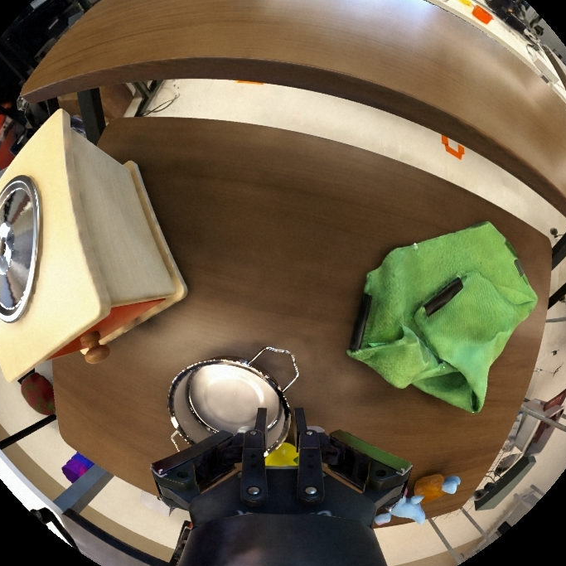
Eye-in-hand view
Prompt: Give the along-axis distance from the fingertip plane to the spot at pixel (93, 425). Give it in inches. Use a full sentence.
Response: Looking down the gripper's axis, the fingertips are behind the spot at pixel (93, 425) by 0.9 inches.

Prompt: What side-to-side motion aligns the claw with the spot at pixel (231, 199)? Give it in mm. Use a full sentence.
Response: To line the gripper up with the spot at pixel (231, 199), it needs to move 43 millimetres to the left.

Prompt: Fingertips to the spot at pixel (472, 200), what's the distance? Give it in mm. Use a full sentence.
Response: From the end effector fingertips to the spot at pixel (472, 200) it is 286 millimetres.

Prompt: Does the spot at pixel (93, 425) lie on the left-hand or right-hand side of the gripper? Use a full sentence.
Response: The lateral correction needed for the spot at pixel (93, 425) is to the left.

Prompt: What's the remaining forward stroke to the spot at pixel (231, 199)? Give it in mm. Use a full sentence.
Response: The fingertips would draw even with the spot at pixel (231, 199) after a forward move of 13 millimetres.

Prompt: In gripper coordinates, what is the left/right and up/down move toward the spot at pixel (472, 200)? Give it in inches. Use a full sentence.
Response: The alignment correction needed for the spot at pixel (472, 200) in the tool frame is 8.2 inches to the right and 7.7 inches up.

